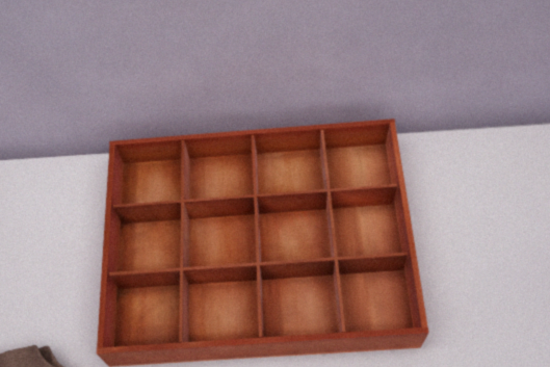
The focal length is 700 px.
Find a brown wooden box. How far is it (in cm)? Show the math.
Pixel: (318, 204)
Edges: (103, 256), (412, 232)
Apparent size = sqrt((412 - 103)^2 + (256 - 232)^2) = 310 px
Actual size: about 34.8 cm
Depth = focal length * actual size / apparent size = 700 * 34.8 / 310 = 78.6 cm
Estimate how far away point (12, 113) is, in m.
0.834
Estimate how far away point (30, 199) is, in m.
0.875
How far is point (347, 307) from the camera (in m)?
0.772
